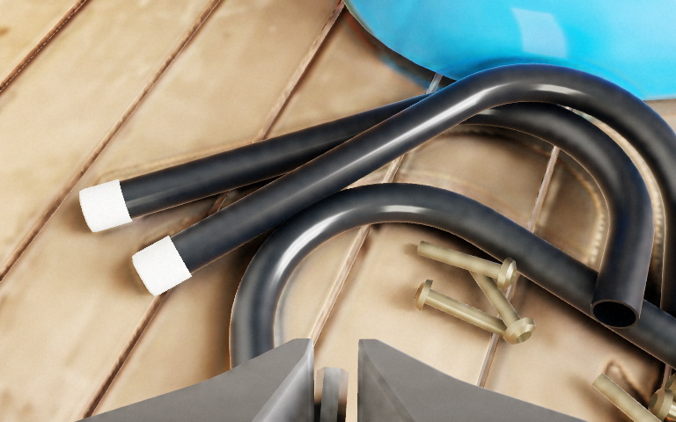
Between pixel x=495, y=20 and pixel x=624, y=393, the one that comes first in depth is pixel x=624, y=393.
From the look of it, the curved black tube near x=619, y=188 is 22 centimeters from the camera.
Looking through the camera, the brass screw near x=439, y=299 is about 21 centimeters away.
Measured from the camera, pixel x=554, y=134 is 24 centimeters away.
